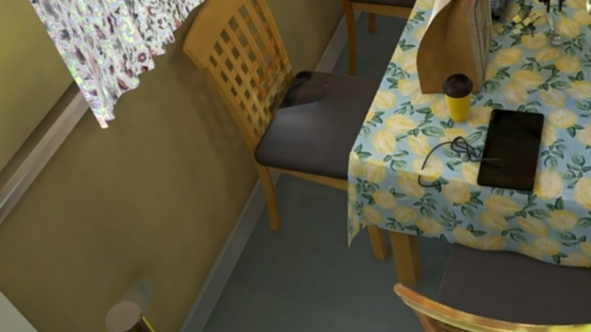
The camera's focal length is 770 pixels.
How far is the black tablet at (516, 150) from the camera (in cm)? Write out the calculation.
Actual size ≈ 14.6 cm
Opposite edges: (484, 145), (538, 154)
Size in the image = √((538 − 484)² + (154 − 145)²) = 55 px
Distance = focal length × actual size / size in the image = 770 × 14.6 / 55 = 204.4 cm
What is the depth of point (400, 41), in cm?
240.3
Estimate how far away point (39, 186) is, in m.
1.80
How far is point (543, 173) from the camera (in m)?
1.99
